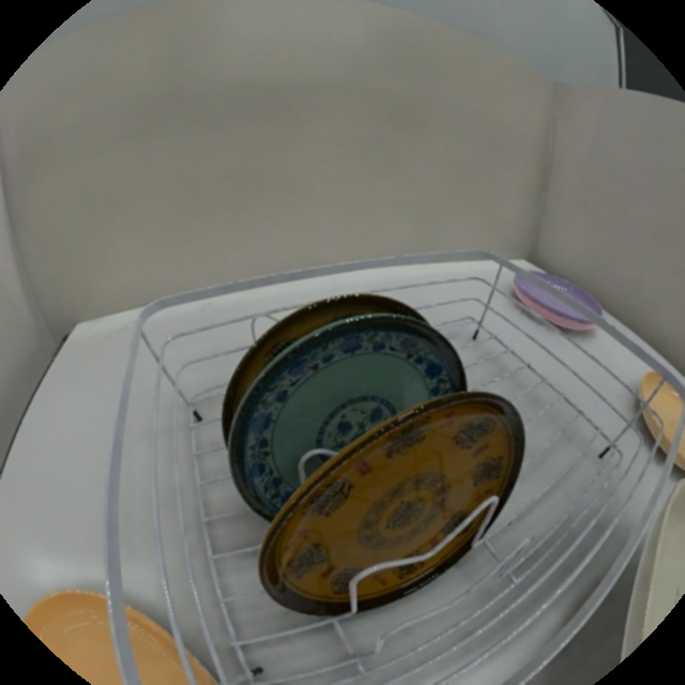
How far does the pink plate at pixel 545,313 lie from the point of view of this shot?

about 40.6 centimetres

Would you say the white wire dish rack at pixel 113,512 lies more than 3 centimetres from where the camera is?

yes

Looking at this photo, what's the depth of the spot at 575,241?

about 56.0 centimetres

